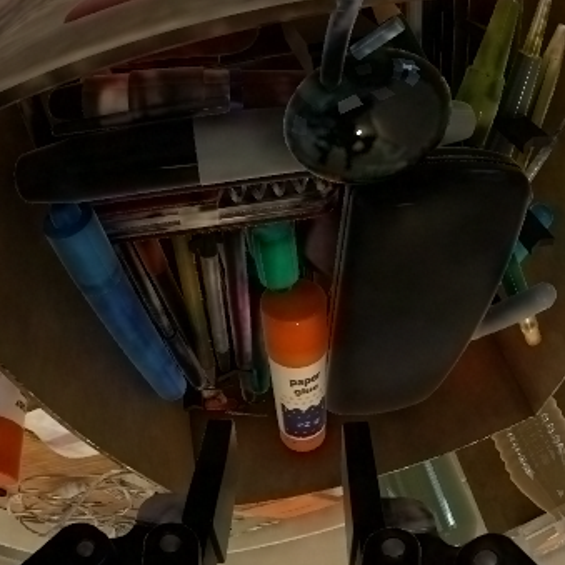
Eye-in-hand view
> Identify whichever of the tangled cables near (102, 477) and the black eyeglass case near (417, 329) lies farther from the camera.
the tangled cables
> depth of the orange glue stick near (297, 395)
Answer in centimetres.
~19.4cm
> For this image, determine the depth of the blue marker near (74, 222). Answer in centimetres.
~11.1cm
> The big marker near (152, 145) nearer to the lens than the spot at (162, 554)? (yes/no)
no
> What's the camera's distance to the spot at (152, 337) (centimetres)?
~16.5cm
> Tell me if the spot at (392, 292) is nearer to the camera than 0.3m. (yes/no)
yes
